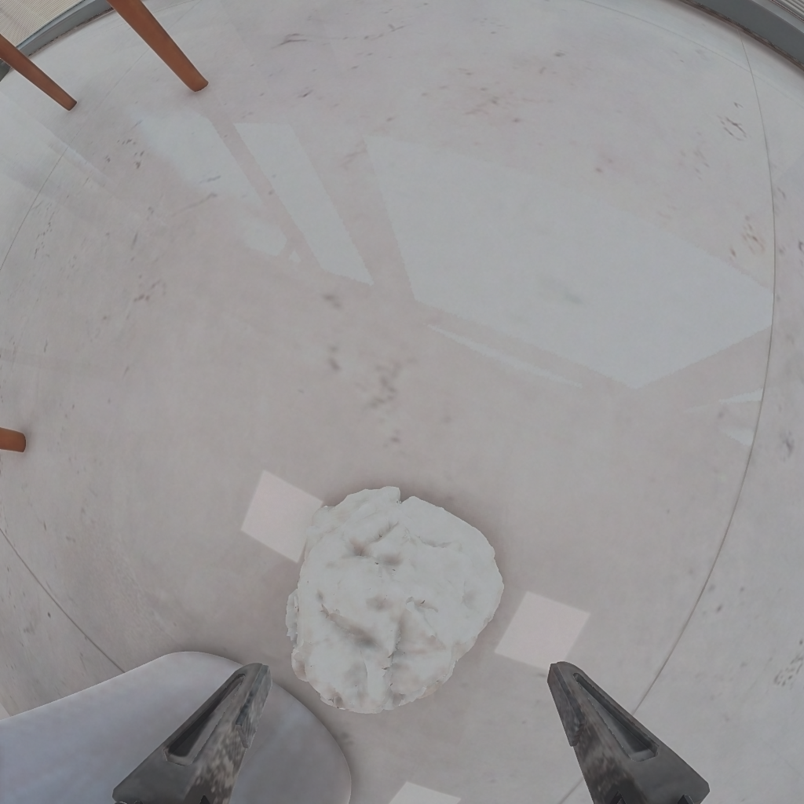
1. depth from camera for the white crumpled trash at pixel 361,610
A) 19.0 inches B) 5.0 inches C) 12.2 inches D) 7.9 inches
B
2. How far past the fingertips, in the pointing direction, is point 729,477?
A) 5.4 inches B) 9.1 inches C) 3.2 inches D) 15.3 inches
C
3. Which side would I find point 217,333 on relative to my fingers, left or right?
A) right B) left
B
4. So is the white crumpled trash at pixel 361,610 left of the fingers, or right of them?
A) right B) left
B
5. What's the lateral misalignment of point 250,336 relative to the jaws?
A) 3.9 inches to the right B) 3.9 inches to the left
B
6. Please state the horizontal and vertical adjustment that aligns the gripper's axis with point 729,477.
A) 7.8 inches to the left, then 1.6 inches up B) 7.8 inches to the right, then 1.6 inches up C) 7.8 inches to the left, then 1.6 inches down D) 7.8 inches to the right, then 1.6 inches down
B
